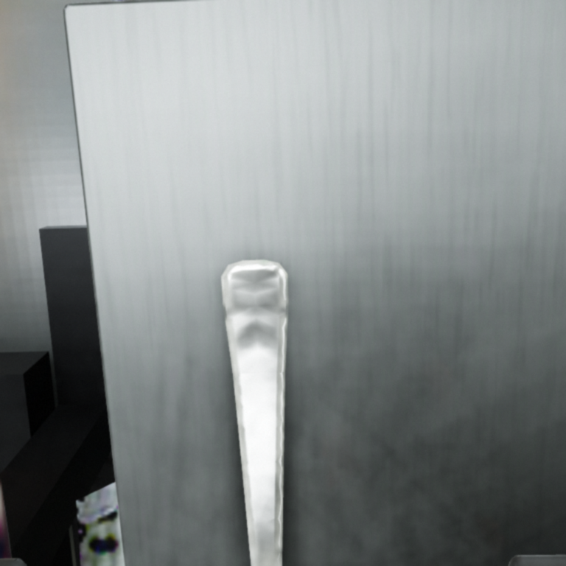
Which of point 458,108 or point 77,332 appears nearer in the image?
point 458,108

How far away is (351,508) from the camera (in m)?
0.17

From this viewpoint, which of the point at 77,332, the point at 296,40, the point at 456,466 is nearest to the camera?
the point at 296,40

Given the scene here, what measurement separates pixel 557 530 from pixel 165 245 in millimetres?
136

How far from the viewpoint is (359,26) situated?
147 mm

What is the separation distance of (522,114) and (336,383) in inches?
3.25

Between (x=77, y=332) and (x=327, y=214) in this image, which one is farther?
(x=77, y=332)

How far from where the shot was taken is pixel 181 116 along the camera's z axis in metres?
0.15

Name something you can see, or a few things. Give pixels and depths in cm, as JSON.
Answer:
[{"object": "silver utensil", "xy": [261, 443], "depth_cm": 16.3}]

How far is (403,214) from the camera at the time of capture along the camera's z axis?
0.16 metres

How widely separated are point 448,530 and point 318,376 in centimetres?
6.0

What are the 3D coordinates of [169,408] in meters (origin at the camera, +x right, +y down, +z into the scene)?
(-0.030, 0.034, 0.167)

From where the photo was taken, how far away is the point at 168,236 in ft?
0.52

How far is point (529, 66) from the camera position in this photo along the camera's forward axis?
14.9 centimetres

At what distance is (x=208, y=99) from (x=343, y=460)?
102mm

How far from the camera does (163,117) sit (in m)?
0.15

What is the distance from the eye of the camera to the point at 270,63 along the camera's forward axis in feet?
0.49

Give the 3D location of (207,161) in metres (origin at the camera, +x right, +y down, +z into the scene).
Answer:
(-0.019, -0.030, 0.153)
